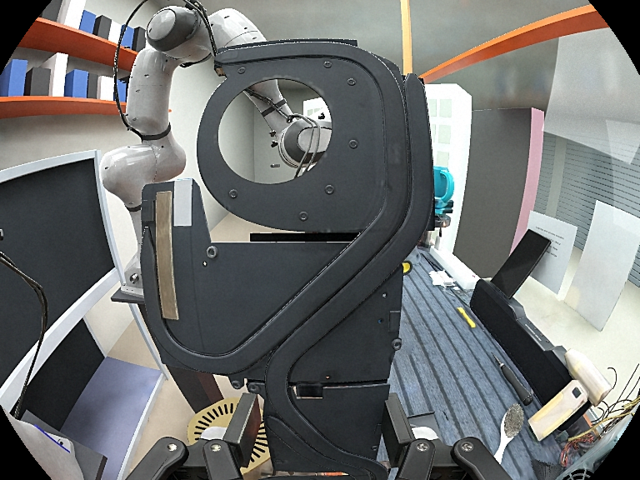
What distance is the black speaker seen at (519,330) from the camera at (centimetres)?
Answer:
Close to 36.1 centimetres.
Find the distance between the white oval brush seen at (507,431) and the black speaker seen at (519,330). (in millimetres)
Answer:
Somewhere around 214 millimetres.
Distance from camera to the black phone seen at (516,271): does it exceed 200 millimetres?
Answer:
yes
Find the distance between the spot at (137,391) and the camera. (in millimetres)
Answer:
Somewhere near 858 millimetres.
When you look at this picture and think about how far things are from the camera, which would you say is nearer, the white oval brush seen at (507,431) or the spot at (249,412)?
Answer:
The spot at (249,412).
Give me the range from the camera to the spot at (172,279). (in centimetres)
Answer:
10.0 centimetres from the camera.
